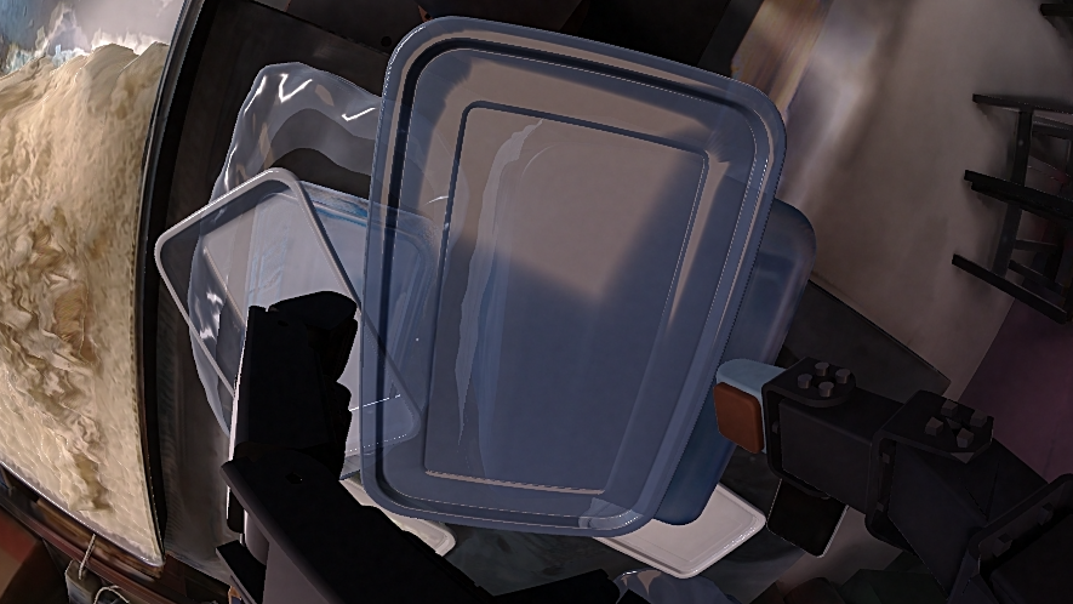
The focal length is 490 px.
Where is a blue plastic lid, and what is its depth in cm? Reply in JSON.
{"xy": [599, 260], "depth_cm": 12.9}
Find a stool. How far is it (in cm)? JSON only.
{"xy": [1062, 206], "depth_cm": 60.4}
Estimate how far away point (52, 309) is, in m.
0.212
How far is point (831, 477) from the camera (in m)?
0.102
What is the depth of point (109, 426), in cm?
28.1
